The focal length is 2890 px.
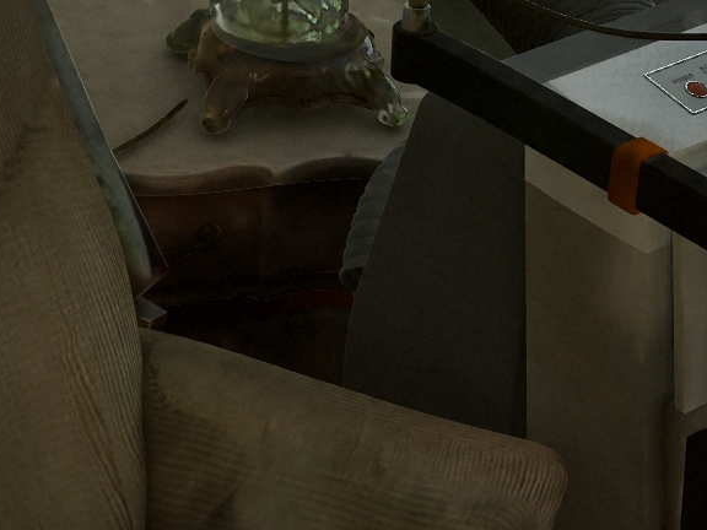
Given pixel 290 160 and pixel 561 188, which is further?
pixel 290 160

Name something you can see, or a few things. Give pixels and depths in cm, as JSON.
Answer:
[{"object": "table lamp", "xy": [300, 42], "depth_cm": 241.2}]

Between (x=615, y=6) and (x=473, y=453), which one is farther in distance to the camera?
(x=615, y=6)

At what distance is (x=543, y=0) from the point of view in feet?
8.625

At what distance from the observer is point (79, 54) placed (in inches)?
98.69

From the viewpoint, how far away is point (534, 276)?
6.454ft

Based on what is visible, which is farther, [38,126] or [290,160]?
[290,160]

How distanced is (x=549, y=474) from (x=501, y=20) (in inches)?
32.69

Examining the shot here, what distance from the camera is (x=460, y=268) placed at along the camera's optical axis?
2056 mm

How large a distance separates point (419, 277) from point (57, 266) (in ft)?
0.914

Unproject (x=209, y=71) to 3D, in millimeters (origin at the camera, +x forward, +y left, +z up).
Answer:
(2427, 121, 162)

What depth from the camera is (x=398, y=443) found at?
77.28 inches

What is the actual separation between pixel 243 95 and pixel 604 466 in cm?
56.3

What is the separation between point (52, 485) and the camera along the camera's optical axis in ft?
6.453

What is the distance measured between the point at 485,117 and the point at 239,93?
981 millimetres

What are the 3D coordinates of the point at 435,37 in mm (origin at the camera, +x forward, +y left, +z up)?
(1448, -41, 114)

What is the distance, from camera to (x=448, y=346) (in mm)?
2092

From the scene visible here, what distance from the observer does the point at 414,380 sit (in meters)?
2.136
